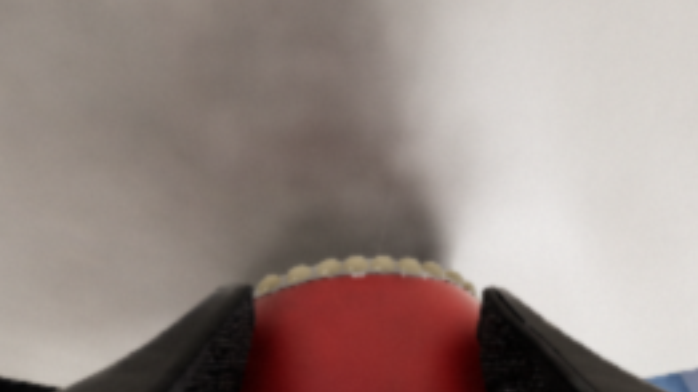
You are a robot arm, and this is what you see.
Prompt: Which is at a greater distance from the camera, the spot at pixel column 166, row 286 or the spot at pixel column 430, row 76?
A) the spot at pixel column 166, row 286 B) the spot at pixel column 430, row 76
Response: A

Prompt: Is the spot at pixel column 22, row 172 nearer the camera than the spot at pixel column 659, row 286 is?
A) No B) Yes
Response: B

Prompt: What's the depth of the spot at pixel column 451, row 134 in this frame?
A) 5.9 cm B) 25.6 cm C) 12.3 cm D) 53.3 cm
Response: C

